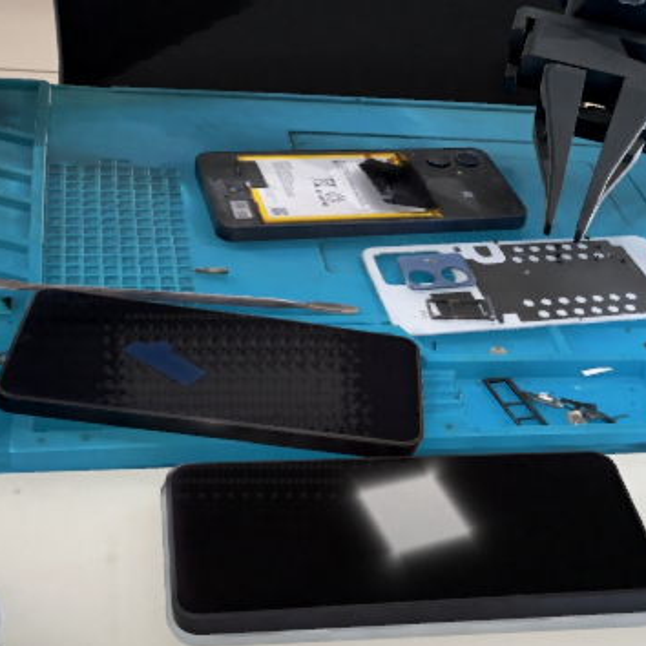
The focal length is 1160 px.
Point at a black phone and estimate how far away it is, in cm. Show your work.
Pixel: (154, 382)
Edges: (9, 347), (423, 399)
Size in pixels = sqrt((423 - 9)^2 + (399 - 347)^2) = 417 px
Physical size ≈ 16.3 cm
Distance = focal length * physical size / size in pixels = 1160 * 16.3 / 417 = 45.3 cm
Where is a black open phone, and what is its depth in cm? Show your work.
Pixel: (437, 192)
Edges: (202, 197), (514, 189)
Size in pixels = sqrt((514 - 202)^2 + (197 - 189)^2) = 312 px
Physical size ≈ 16.7 cm
Distance = focal length * physical size / size in pixels = 1160 * 16.7 / 312 = 62.1 cm
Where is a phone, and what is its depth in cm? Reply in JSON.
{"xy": [243, 639], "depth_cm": 37.8}
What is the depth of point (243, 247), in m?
0.56
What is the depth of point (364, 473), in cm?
43.3
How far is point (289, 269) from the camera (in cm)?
55.2
